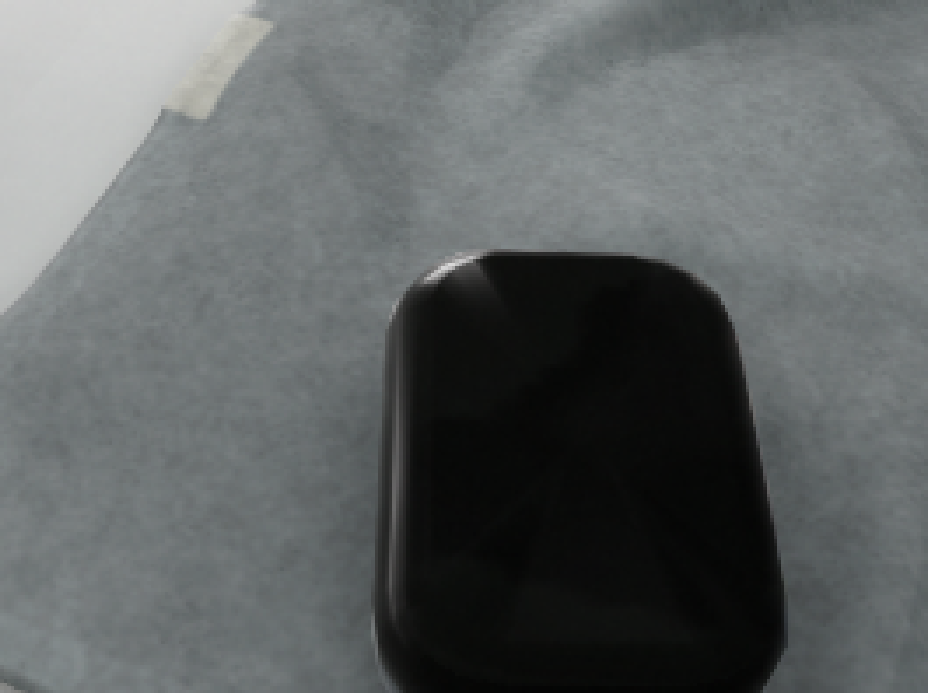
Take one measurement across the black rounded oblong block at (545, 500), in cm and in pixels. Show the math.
Physical span ≈ 6.3 cm
Endpoints: (378, 500), (769, 500)
Span in the image = 769 - 378 = 391 px
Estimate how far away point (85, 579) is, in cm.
21.1
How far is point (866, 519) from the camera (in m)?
0.213
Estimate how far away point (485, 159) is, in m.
0.293
